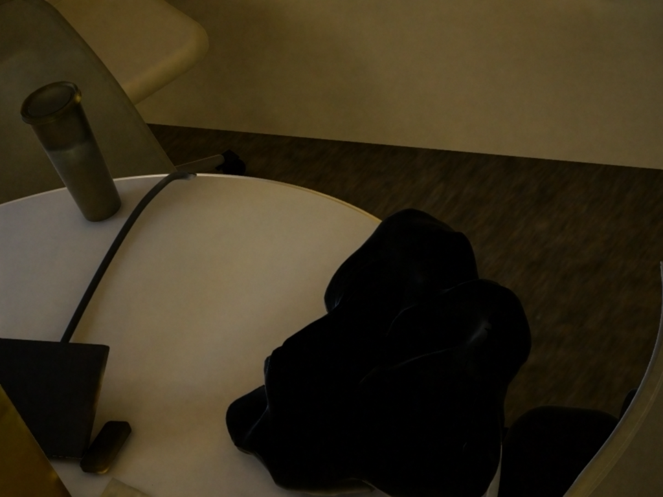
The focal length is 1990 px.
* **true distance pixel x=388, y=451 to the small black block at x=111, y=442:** 0.44 m
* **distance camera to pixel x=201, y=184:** 2.94 m
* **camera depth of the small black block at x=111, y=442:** 2.54 m
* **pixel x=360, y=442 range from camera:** 2.29 m
